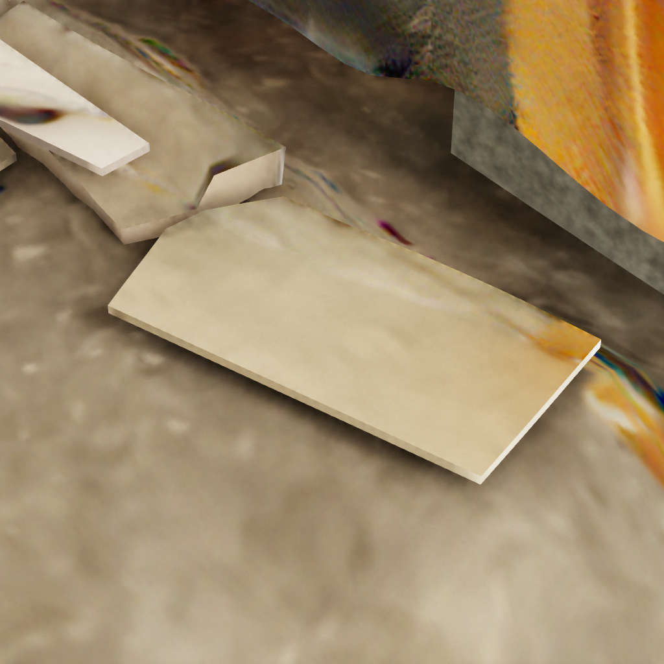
(1) Is the point at [327, 77] nearer the camera than the offcut seen at [264, 272], or is it the reverse?
A) the point at [327, 77] B) the offcut seen at [264, 272]
Solution: B
(2) Say the depth of the cardboard offcuts seen at [95, 148].
A) 1139 millimeters B) 544 millimeters C) 1648 millimeters D) 787 millimeters
Solution: B
(3) Looking at this photo, what's the depth of the point at [402, 563]?
A) 447 millimeters B) 961 millimeters
Solution: A
(4) need distance the cardboard offcuts seen at [95, 148] to the offcut seen at [264, 272]
A) 73 millimeters B) 143 millimeters
Solution: A
(5) Report the depth value at the point at [158, 548].
A) 878 millimeters B) 469 millimeters
Solution: B
(6) is the point at [247, 521] further away than 800 millimeters from cam
A) No B) Yes
Solution: A
(7) What's the camera depth reading for the point at [372, 391]?
A) 318 millimeters B) 472 millimeters C) 698 millimeters
Solution: B
(8) Find the depth of the point at [237, 238].
A) 535 millimeters B) 267 millimeters
Solution: A
